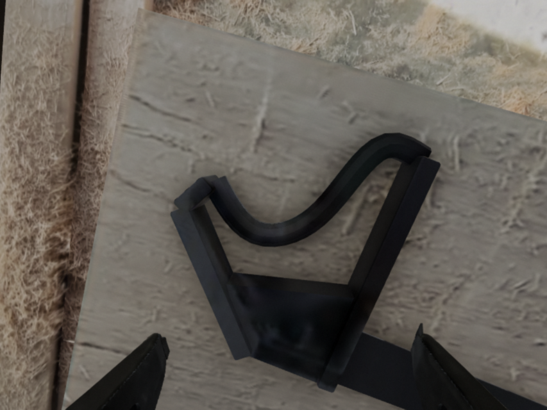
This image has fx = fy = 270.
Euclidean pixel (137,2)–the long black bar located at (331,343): 96.0 cm
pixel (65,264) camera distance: 90.6 cm
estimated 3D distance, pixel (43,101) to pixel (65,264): 48.8 cm
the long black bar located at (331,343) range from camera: 11.2 cm
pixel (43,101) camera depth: 75.0 cm
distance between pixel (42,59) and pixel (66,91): 8.5 cm
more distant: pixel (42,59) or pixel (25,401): Pixel (25,401)
